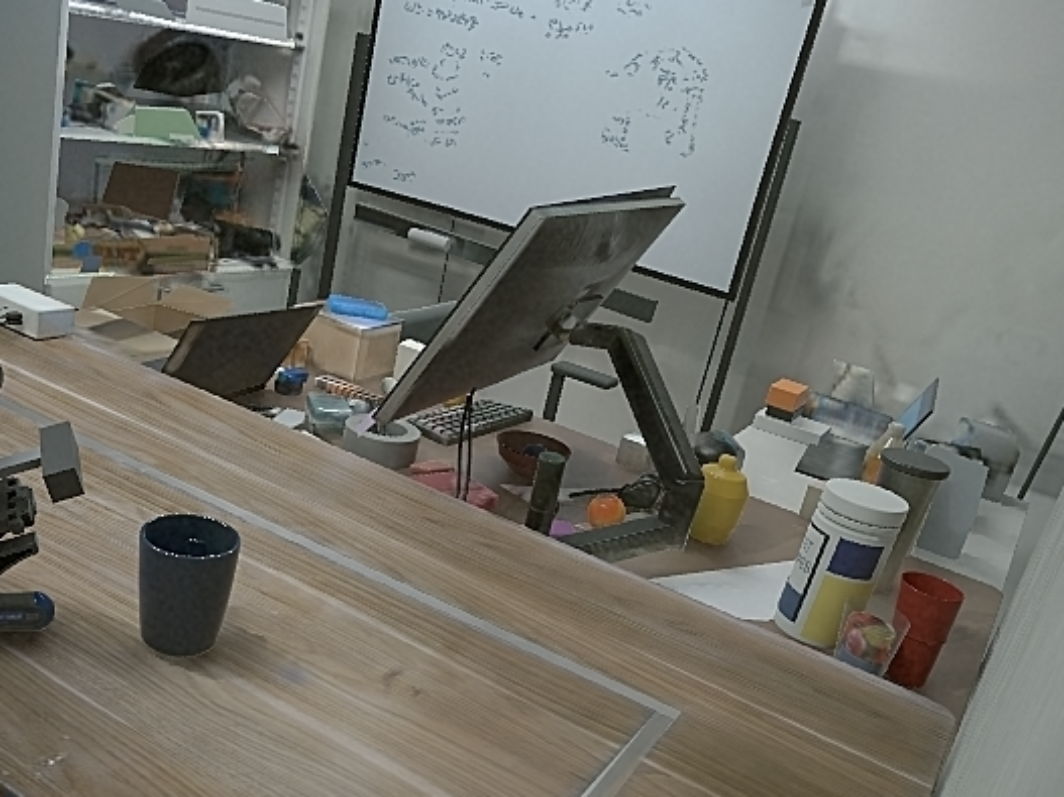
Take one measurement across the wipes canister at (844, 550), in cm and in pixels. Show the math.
Actual span ≈ 22.8 cm
Opposite edges: (806, 643), (872, 484)
Span in the image = √((872 − 806)² + (643 − 484)²) = 172 px
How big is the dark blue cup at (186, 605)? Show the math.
Actual span ≈ 12.5 cm
Opposite edges: (184, 657), (191, 514)
Span in the image = √((191 − 184)² + (657 − 514)²) = 143 px
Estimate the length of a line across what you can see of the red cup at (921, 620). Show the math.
Actual span ≈ 14.5 cm
Opposite edges: (900, 683), (936, 577)
Span in the image = √((936 − 900)² + (683 − 577)²) = 112 px
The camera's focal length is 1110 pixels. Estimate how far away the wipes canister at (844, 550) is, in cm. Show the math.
Depth = focal length × actual span ÷ span in the image = 1110 × 22.8 ÷ 172 = 147.1 cm
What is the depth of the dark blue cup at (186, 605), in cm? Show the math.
Depth = focal length × actual span ÷ span in the image = 1110 × 12.5 ÷ 143 = 97.0 cm
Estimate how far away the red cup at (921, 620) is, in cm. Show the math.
Depth = focal length × actual span ÷ span in the image = 1110 × 14.5 ÷ 112 = 143.7 cm
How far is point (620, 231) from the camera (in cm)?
164.5
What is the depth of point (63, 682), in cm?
89.8
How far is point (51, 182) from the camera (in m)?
2.651
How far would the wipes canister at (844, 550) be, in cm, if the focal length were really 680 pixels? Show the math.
Depth = focal length × actual span ÷ span in the image = 680 × 22.8 ÷ 172 = 90.1 cm
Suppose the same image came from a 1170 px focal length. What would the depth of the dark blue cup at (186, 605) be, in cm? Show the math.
Depth = focal length × actual span ÷ span in the image = 1170 × 12.5 ÷ 143 = 102.3 cm
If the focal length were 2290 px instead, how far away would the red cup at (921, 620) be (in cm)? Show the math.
Depth = focal length × actual span ÷ span in the image = 2290 × 14.5 ÷ 112 = 296.5 cm
